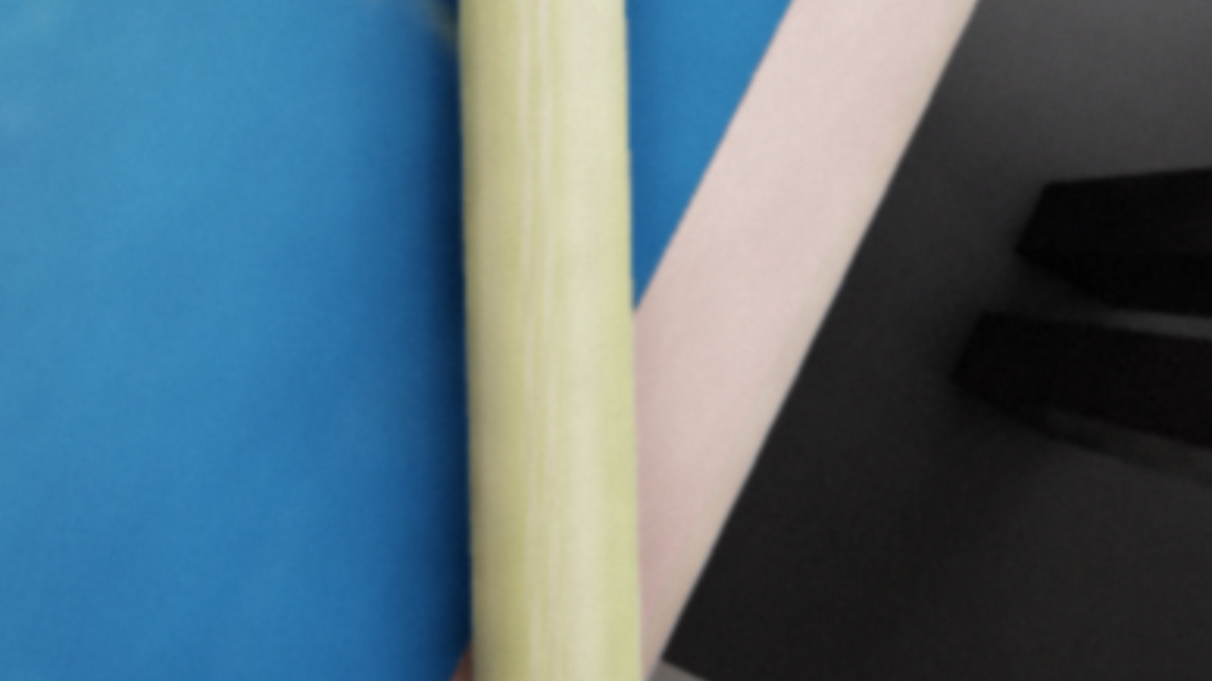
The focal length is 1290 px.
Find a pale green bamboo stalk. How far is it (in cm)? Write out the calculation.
Pixel: (576, 554)
Endpoints: (462, 217), (630, 213)
Size in the image = √((630 - 462)² + (217 - 213)²) = 168 px
Physical size ≈ 2.1 cm
Distance from the camera = focal length × physical size / size in the image = 1290 × 2.1 / 168 = 16.1 cm
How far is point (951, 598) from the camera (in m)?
0.812
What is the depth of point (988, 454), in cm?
81.9
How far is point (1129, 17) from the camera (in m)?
0.847
